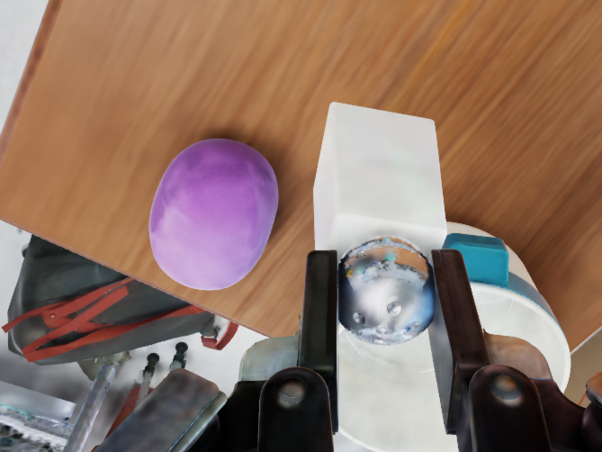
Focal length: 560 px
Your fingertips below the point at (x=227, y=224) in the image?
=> Yes.
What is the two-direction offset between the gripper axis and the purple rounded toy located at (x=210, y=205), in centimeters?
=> Left: 6.5 centimeters; down: 3.3 centimeters.
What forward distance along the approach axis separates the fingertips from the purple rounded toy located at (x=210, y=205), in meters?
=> 0.083 meters.
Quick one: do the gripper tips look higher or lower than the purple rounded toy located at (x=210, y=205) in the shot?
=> Lower.
